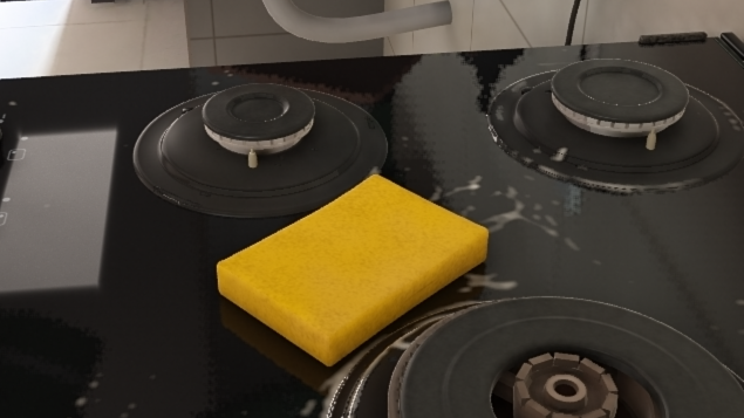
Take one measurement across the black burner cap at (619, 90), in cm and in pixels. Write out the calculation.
Real size ~ 8.3 cm
Opposite edges: (550, 84), (688, 97)
Size in the image = sqrt((688 - 550)**2 + (97 - 84)**2) = 139 px
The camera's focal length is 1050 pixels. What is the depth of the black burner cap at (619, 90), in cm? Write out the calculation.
Distance from the camera = focal length * real size / size in the image = 1050 * 8.3 / 139 = 62.7 cm
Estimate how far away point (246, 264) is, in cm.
52.4
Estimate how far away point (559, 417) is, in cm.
40.8
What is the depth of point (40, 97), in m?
0.728
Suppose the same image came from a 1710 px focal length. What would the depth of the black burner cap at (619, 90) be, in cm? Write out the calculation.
Distance from the camera = focal length * real size / size in the image = 1710 * 8.3 / 139 = 102.1 cm
